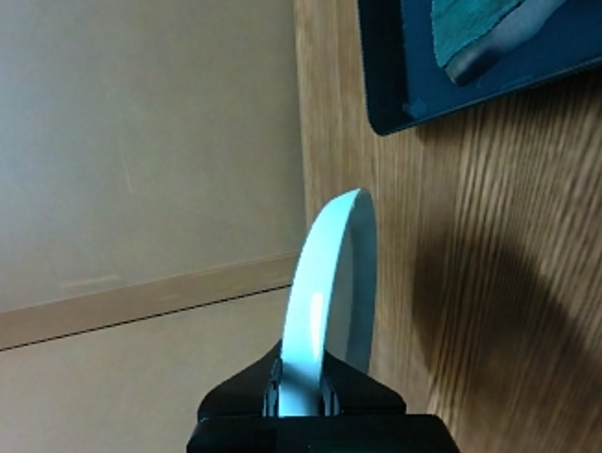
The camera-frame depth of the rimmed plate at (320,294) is 12.0 centimetres.
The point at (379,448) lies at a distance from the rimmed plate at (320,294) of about 5.6 centimetres.
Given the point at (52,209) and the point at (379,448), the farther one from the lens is the point at (52,209).
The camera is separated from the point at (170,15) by 42.6 centimetres.
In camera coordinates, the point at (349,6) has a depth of 31.6 centimetres.
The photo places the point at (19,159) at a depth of 42.5 centimetres.
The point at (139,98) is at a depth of 44.8 centimetres.
